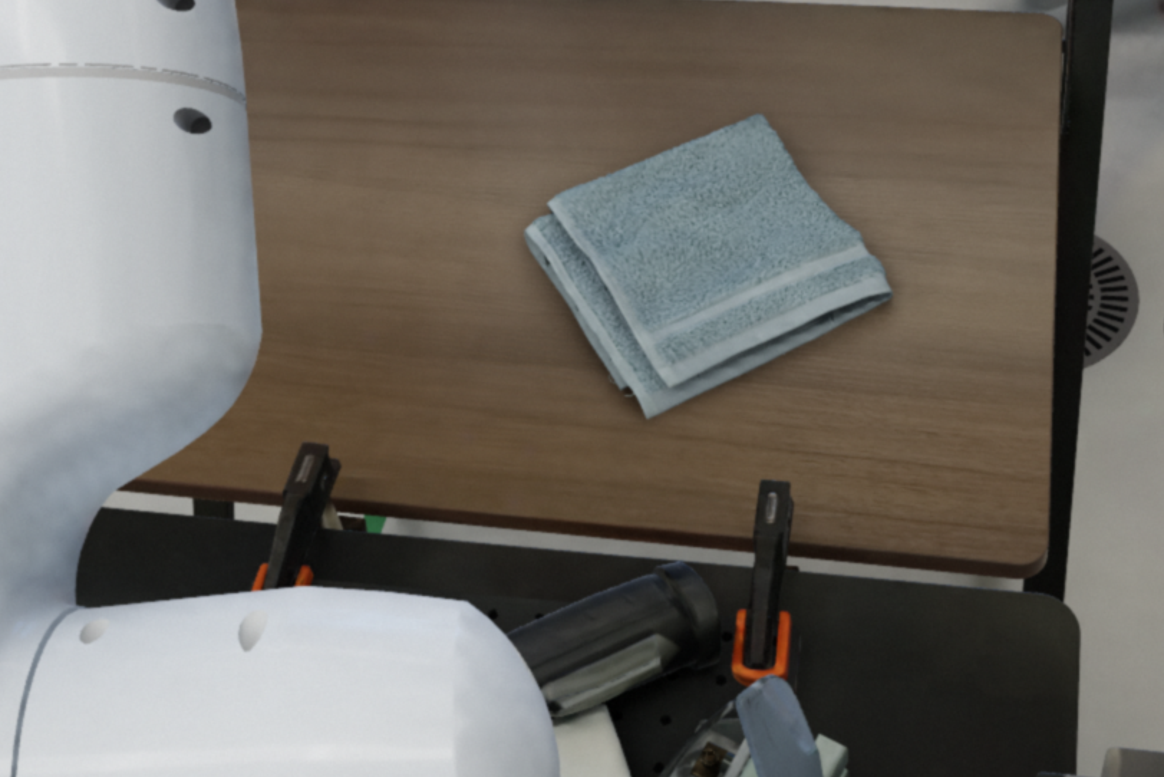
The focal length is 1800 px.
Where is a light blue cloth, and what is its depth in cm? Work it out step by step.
Pixel: (711, 276)
Edge pixels: (577, 320), (822, 200)
Size in pixels = √((822 − 577)² + (320 − 200)²) = 273 px
Physical size ≈ 17.6 cm
Distance = focal length × physical size ÷ size in pixels = 1800 × 17.6 ÷ 273 = 116.0 cm
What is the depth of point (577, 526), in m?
1.03
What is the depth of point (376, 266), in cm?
117.0
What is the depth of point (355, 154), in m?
1.24
